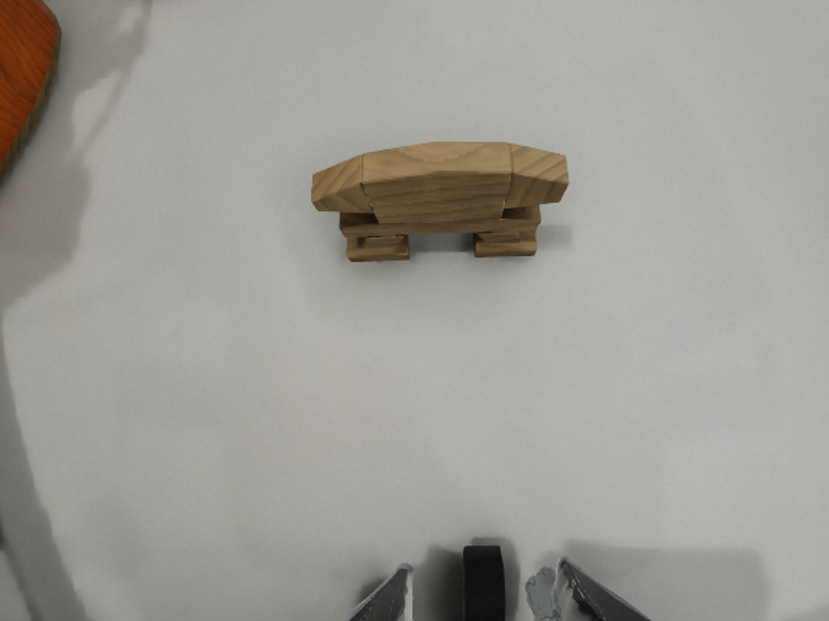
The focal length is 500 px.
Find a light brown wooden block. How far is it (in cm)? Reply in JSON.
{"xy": [385, 187], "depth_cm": 8.7}
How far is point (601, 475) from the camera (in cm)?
11.2
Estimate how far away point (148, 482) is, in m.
0.112
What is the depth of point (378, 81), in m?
0.138
